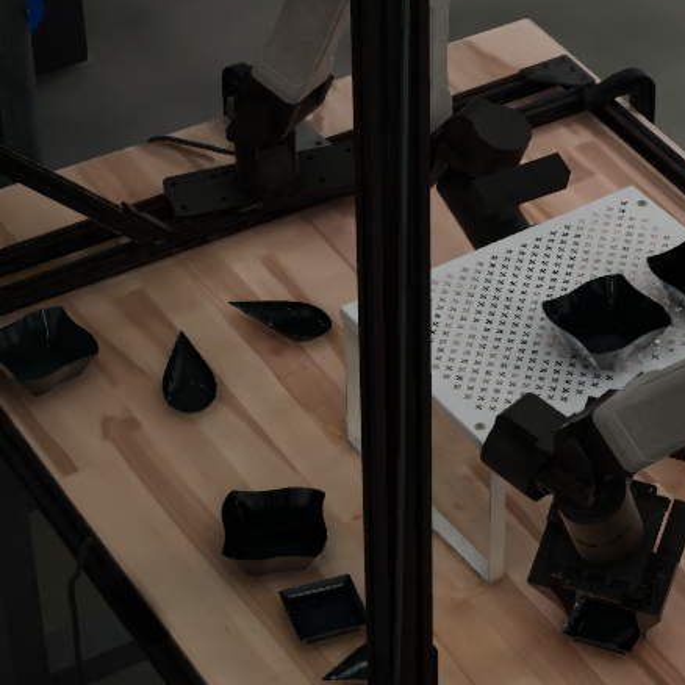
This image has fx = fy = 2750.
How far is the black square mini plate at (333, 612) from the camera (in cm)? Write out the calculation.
Real span: about 6.1 cm
Opposite edges: (289, 618), (361, 600)
Span in pixels = sqrt((361 - 289)^2 + (618 - 600)^2) = 74 px
Distance = focal length * real span / span in pixels = 2750 * 6.1 / 74 = 226.7 cm
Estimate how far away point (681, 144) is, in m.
4.328
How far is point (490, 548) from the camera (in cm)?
229.4
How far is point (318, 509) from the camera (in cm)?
235.4
